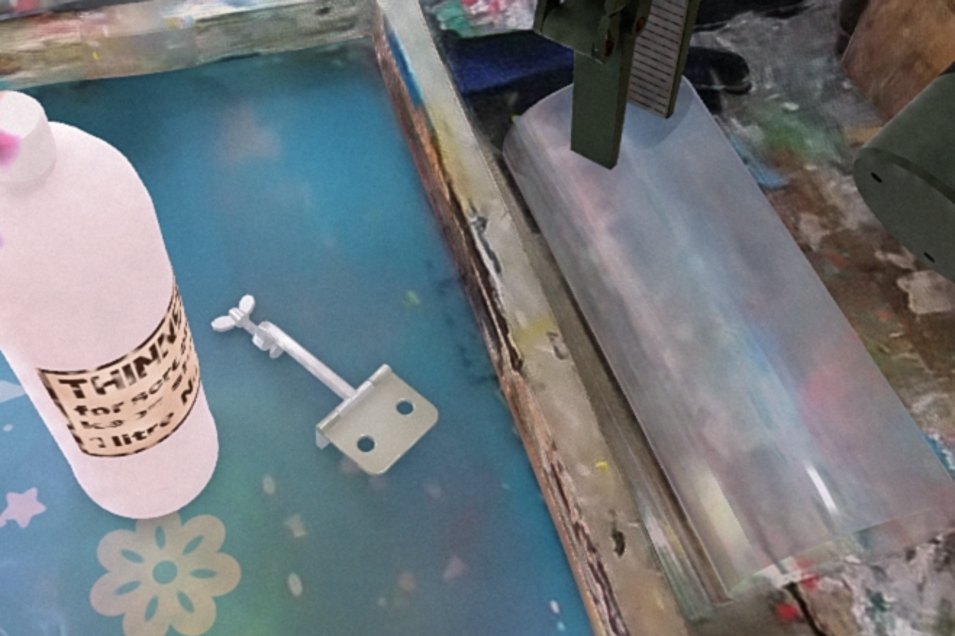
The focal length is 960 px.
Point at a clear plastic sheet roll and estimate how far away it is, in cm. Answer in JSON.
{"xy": [773, 402], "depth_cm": 48.2}
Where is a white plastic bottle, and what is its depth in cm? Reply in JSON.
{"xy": [141, 409], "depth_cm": 42.0}
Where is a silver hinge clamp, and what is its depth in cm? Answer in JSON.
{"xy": [390, 429], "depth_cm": 52.3}
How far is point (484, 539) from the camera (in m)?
0.520
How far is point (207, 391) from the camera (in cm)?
55.6
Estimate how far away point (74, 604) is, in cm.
49.3
